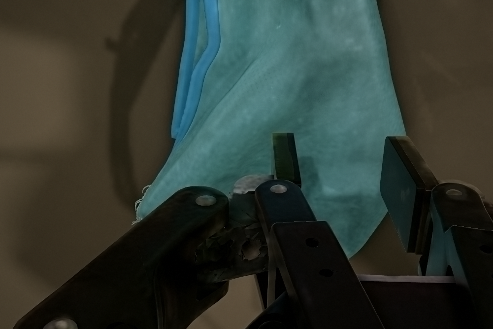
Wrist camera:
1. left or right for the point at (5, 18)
Hmm, left.
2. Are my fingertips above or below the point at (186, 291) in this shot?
The fingertips appear above the point at (186, 291) in the shot.
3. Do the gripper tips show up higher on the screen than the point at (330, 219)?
Yes.
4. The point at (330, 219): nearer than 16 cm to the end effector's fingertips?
Yes
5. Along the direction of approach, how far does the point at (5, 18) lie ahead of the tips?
Something like 57 mm.
